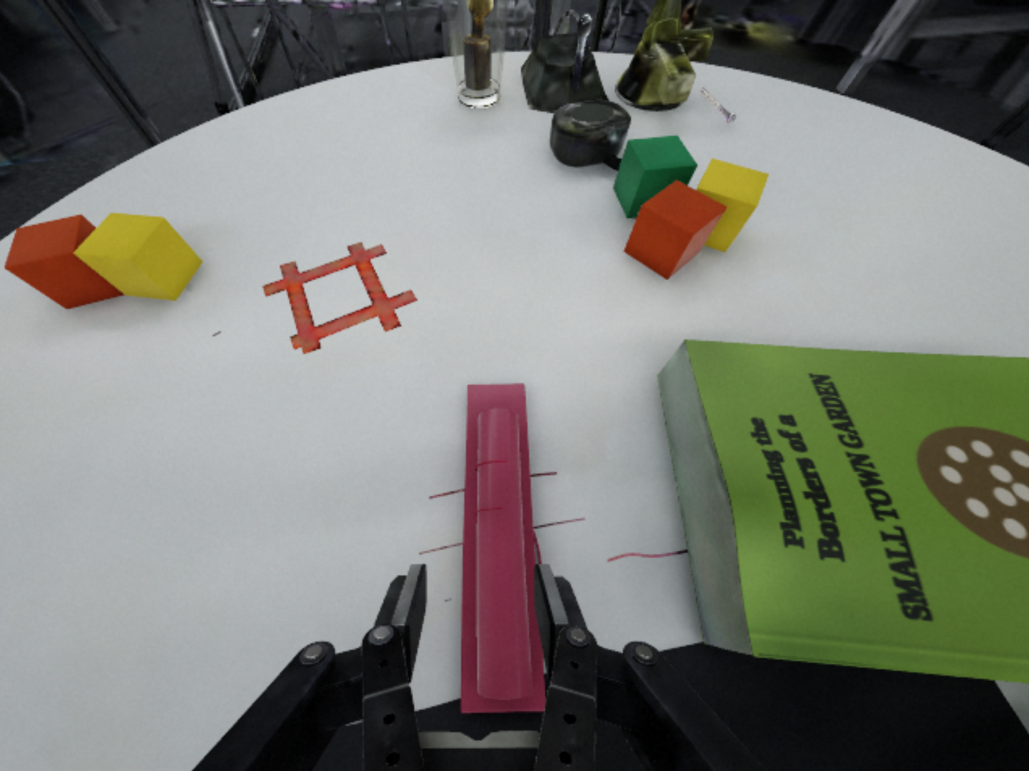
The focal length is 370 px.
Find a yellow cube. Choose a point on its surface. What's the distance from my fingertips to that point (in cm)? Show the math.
Where the fingertips would meet: at (480, 581), depth ≈ 16.6 cm
Yellow cube: at (127, 262), depth ≈ 29.6 cm
Forward = object depth − fingertip depth = 29.6 − 16.6 = 13.0 cm
Right of the fingertips ≈ -28.0 cm
Down from the fingertips ≈ -18.4 cm
Distance = √(forward² + right² + down²) = √(13.0² + (-28.0)² + (-18.4)²) = 35.9 cm
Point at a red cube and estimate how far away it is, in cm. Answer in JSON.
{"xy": [50, 256], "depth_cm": 29.4}
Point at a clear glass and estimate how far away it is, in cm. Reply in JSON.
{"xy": [479, 21], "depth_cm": 40.2}
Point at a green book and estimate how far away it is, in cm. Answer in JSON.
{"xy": [882, 501], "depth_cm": 19.4}
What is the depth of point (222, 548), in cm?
23.7
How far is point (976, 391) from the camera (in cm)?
22.8
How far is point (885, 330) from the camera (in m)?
0.31
